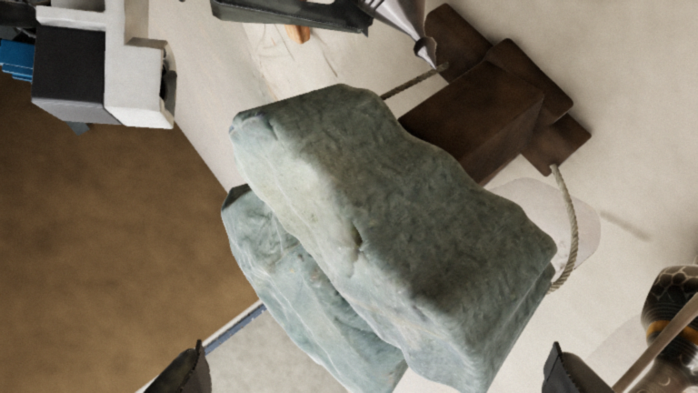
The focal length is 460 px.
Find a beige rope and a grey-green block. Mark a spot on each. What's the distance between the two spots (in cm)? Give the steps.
Beige rope: at (557, 175), depth ≈ 44.1 cm
Grey-green block: at (456, 282), depth ≈ 29.0 cm
Gap across the image ≈ 15.0 cm
Depth gap = 44.1 - 29.0 = 15.1 cm
Distance = √(gap across the image² + depth gap²) = √(15.0² + 15.1²) = 21.3 cm
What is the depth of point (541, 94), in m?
0.407
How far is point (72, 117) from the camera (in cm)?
18.7
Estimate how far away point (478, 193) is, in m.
0.344
